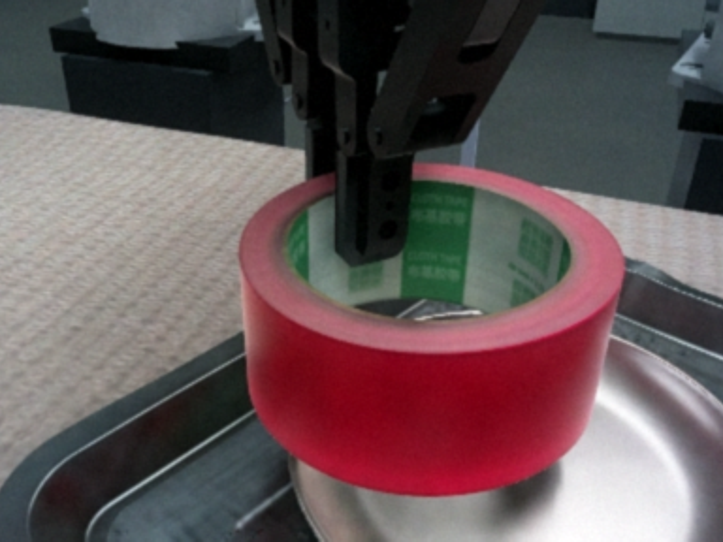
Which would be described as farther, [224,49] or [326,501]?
[224,49]

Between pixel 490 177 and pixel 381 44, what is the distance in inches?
2.48

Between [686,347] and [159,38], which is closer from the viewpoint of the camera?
[686,347]

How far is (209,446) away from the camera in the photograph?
0.240 m

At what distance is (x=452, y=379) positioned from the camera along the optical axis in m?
0.166

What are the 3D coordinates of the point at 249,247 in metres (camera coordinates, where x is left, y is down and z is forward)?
(0.030, -0.006, 0.201)

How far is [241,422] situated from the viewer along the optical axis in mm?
250

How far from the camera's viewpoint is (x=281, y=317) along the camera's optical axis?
0.175 meters

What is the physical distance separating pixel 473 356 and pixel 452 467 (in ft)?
0.107

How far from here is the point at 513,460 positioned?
0.604ft

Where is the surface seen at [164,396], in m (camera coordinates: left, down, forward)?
(0.062, 0.040, 0.239)

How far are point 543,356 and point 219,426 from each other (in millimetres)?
119

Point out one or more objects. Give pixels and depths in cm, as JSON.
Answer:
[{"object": "red tape roll", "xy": [539, 384], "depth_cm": 17.4}]

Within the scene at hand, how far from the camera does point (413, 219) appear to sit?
244 mm

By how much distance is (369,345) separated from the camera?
0.165 meters

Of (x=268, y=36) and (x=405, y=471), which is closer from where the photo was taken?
(x=405, y=471)

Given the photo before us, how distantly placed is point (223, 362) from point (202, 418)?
0.021m

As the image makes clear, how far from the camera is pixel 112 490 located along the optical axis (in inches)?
8.66
